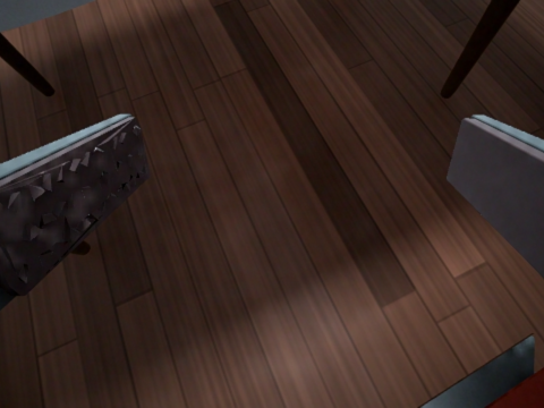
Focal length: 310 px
Tell me if the spot at (x=88, y=34) is beyond 2.5 m from the camera. (yes/no)
No
Looking from the camera, how much further away is the spot at (x=331, y=88) than the spot at (x=278, y=222), in meters?
Roughly 0.158 m
What's the distance from my viewpoint to the spot at (x=105, y=389), in meters?
Roughly 0.731 m
Please report the distance between the lens and the spot at (x=357, y=194). Measure in meters.
Roughly 0.862 m
